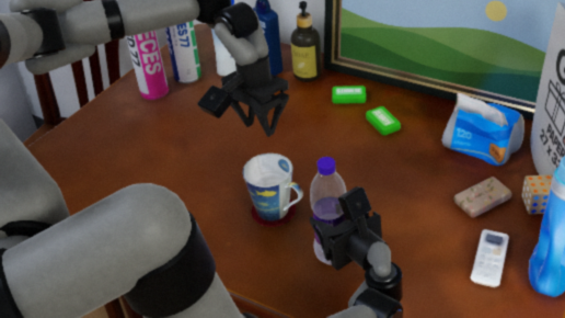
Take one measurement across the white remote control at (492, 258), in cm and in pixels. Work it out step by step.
Real size: about 5.1 cm
Edge pixels: (476, 255), (504, 261)
Size in the image = sqrt((504 - 476)^2 + (261 - 255)^2) = 29 px
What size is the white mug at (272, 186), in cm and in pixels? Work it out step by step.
Real size: about 12.4 cm
Edge pixels: (260, 154), (284, 214)
Size in the image = sqrt((284 - 260)^2 + (214 - 154)^2) = 65 px
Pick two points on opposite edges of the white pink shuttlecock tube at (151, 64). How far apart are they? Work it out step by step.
Real size: about 6.6 cm
Edge pixels: (134, 69), (163, 62)
Size in the image = sqrt((163 - 134)^2 + (69 - 62)^2) = 30 px
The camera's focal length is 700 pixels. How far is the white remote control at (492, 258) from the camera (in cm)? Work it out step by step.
Distance from the camera = focal length * real size / size in the image = 700 * 5.1 / 29 = 123.1 cm
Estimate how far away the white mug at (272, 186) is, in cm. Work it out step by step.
Distance from the camera = focal length * real size / size in the image = 700 * 12.4 / 65 = 133.5 cm
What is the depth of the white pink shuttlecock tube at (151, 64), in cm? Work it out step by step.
Distance from the camera = focal length * real size / size in the image = 700 * 6.6 / 30 = 154.0 cm
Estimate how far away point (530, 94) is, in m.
1.558
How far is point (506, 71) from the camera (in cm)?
155.8
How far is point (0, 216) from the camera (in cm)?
62.3
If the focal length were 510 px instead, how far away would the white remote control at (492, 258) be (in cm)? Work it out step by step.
Distance from the camera = focal length * real size / size in the image = 510 * 5.1 / 29 = 89.7 cm
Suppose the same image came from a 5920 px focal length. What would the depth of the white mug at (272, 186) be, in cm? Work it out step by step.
Distance from the camera = focal length * real size / size in the image = 5920 * 12.4 / 65 = 1129.4 cm
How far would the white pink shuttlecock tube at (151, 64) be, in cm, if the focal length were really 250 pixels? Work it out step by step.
Distance from the camera = focal length * real size / size in the image = 250 * 6.6 / 30 = 55.0 cm
